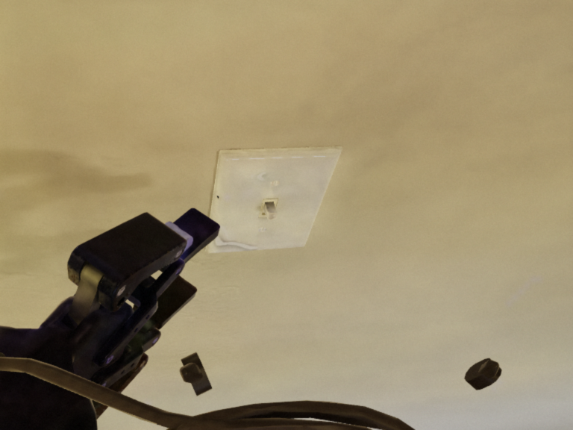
depth of point (233,5) -> about 328 millimetres
Report the depth value at point (239,119). -> about 403 millimetres
Tell me how far into the scene point (287,181) sits, measured from the camera. -> about 458 millimetres
Looking at this photo, what's the depth of point (281,366)? -> about 804 millimetres
How far into the scene is point (326,381), counting from the camera? -> about 882 millimetres
Is point (519,354) at a shallower depth than point (392,201)? Reply YES or NO. -> NO
